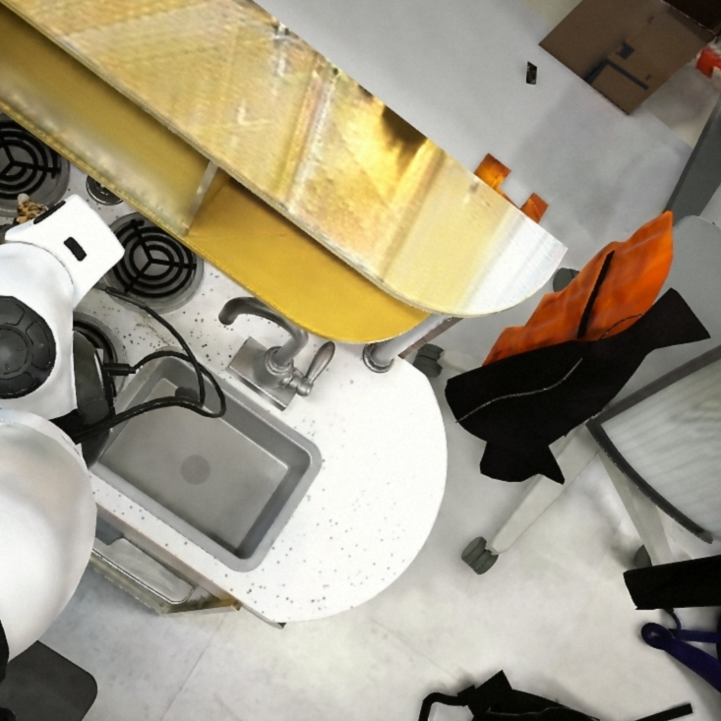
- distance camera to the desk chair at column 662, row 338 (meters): 1.2
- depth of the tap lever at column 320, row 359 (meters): 1.2
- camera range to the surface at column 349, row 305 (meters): 1.0
